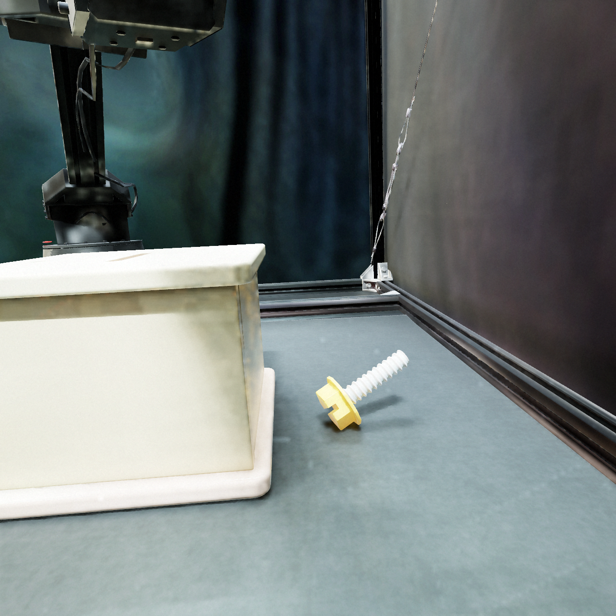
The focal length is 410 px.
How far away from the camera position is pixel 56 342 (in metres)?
0.17

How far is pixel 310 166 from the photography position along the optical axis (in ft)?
2.24

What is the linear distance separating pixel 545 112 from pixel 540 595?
0.26 metres

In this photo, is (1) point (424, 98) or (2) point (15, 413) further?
(1) point (424, 98)

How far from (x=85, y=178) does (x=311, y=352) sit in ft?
1.15

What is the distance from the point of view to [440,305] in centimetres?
47.5

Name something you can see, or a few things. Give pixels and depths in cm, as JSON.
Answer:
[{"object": "yellow headed bolt", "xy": [343, 418], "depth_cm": 23.7}]

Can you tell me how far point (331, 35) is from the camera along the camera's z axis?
64.8cm

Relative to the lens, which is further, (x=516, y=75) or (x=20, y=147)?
(x=20, y=147)

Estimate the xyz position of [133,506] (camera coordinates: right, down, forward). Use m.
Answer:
(-0.079, 0.090, 0.183)

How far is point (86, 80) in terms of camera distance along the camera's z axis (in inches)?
15.09

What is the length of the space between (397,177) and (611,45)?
411 millimetres

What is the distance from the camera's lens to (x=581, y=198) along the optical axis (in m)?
0.23

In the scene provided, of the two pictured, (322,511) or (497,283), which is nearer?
(322,511)

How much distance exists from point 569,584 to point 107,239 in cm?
58.5

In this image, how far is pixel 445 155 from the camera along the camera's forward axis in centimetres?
42.3

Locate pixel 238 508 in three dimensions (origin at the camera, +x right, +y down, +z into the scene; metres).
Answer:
(-0.031, 0.090, 0.183)

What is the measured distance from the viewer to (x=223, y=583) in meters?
0.14
